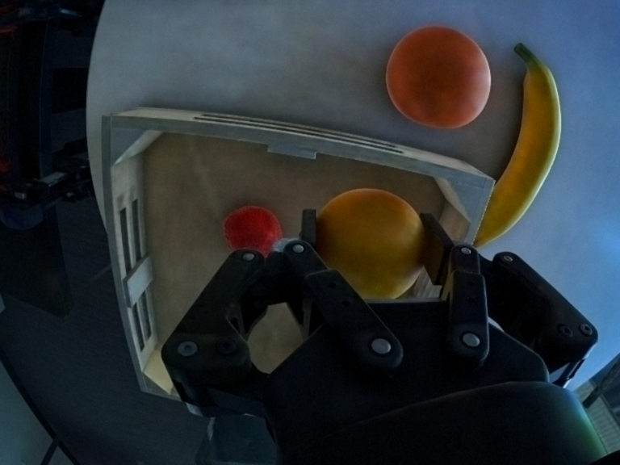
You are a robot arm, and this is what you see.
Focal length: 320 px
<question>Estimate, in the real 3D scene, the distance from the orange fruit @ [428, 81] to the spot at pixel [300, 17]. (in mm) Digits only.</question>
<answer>113</answer>
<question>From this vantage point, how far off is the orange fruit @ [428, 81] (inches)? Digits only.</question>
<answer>6.5</answer>
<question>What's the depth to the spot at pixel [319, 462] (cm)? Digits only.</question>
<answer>4.3</answer>
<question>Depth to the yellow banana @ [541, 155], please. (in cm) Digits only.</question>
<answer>20.7</answer>
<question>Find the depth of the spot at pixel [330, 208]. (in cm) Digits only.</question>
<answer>15.8</answer>
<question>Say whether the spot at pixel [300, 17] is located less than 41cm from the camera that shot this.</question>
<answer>Yes</answer>
